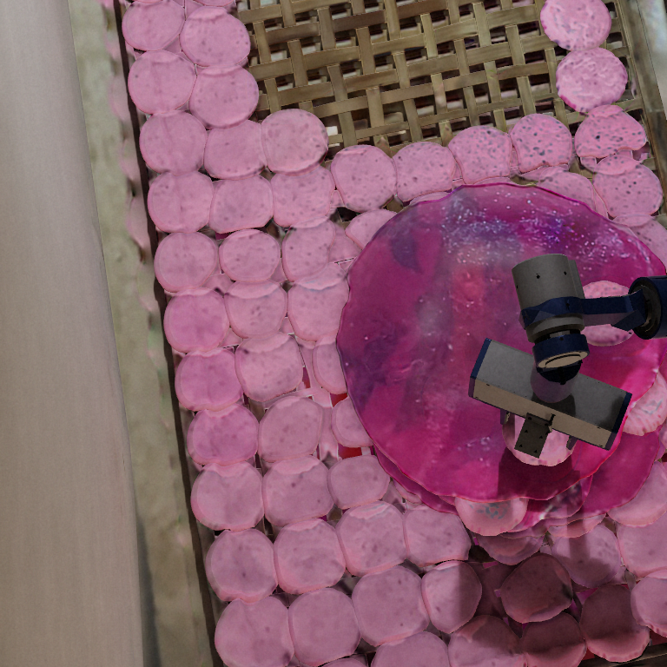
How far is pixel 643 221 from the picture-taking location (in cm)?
238.6

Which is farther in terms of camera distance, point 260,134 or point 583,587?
point 260,134

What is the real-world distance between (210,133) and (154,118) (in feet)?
0.220

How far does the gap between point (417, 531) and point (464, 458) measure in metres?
0.094

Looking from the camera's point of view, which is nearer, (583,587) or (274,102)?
(583,587)

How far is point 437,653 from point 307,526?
0.643 feet

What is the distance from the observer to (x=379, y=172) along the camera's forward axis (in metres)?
2.406

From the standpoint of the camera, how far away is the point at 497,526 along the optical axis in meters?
2.268

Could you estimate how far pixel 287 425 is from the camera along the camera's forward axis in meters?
2.321

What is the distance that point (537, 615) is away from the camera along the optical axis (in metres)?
2.242

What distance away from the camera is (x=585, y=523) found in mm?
2282

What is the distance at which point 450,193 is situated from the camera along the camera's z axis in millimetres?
2389

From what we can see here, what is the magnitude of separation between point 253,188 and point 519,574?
531 mm

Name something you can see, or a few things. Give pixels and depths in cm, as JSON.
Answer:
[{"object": "pink disc", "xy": [288, 152], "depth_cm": 241.9}, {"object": "magenta sheet", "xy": [544, 508], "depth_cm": 227.7}]

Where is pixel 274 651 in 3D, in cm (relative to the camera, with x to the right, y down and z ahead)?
(-6.3, 33.7, 223.8)

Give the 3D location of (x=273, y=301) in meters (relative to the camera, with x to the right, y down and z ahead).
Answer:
(-0.067, -0.035, 2.362)

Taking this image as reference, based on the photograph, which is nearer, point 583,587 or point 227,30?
point 583,587

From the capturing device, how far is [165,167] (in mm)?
2409
